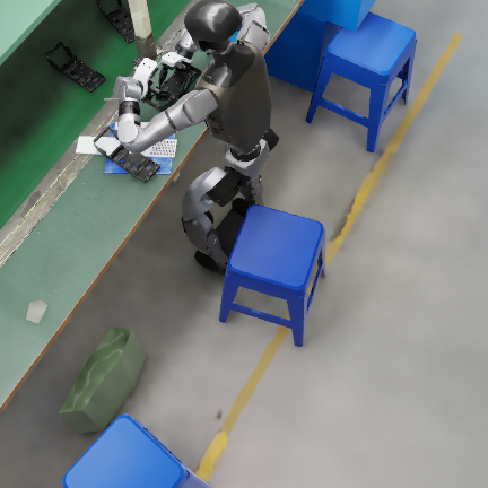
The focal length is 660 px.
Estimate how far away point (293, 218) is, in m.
2.273
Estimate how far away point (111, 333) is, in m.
2.262
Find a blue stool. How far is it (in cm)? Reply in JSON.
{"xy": [348, 57], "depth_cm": 257.6}
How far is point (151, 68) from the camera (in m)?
1.918
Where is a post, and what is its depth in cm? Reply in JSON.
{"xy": [148, 42], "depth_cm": 215.7}
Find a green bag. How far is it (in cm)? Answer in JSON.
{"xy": [119, 367], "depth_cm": 224.4}
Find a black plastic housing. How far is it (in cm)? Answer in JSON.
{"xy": [129, 35], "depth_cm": 230.3}
